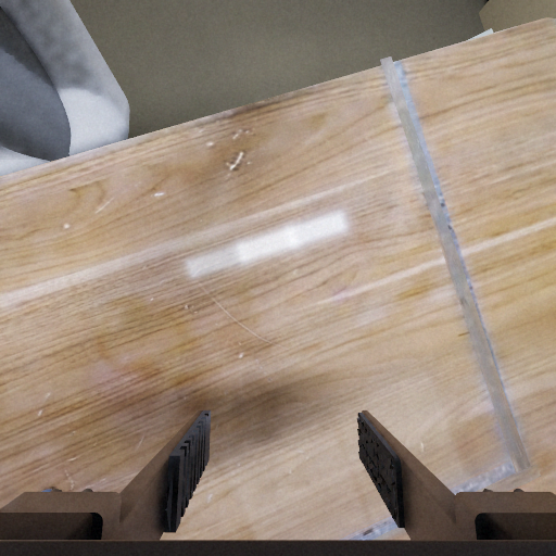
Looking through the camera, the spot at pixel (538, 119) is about 25 centimeters away.
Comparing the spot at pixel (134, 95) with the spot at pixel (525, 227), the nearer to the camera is the spot at pixel (525, 227).
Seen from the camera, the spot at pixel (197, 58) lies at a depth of 108 centimeters.
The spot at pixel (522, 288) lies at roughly 25 centimeters from the camera.
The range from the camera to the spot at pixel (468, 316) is 25 centimeters.
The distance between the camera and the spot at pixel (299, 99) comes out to 23 centimeters.
